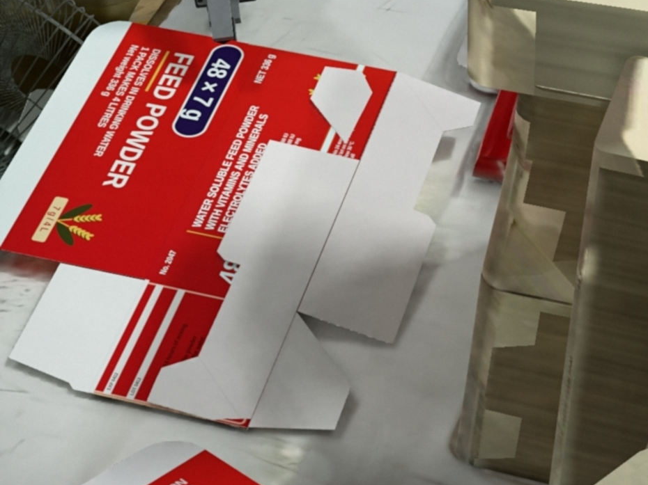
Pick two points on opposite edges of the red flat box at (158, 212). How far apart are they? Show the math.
Physical span ≈ 26.5 cm
Edge pixels: (2, 176), (418, 273)
Apparent span = √((418 - 2)² + (273 - 176)²) = 427 px
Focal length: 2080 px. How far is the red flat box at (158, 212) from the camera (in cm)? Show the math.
Depth = focal length · physical span / apparent span = 2080 · 26.5 / 427 = 129.1 cm
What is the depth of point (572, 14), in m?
0.951
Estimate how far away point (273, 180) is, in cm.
128.0
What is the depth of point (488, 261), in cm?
103.6
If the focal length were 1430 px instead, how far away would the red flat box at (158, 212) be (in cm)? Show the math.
Depth = focal length · physical span / apparent span = 1430 · 26.5 / 427 = 88.7 cm
